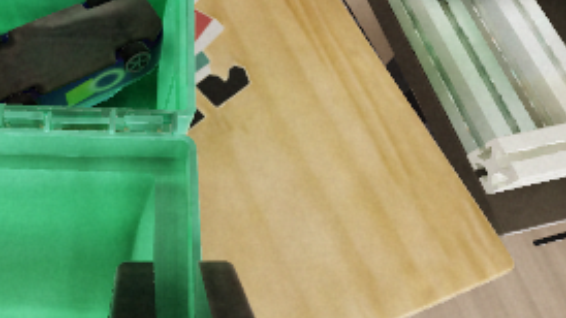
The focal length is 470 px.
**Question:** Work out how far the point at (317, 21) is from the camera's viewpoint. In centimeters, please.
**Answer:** 21.8 cm

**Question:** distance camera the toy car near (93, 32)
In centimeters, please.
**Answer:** 14.7 cm

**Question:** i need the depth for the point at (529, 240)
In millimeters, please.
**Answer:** 1387 mm

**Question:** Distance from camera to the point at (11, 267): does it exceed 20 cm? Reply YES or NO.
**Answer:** NO

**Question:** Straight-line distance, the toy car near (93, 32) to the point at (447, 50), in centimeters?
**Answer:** 38.9 cm

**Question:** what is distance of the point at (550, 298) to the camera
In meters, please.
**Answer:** 1.338 m

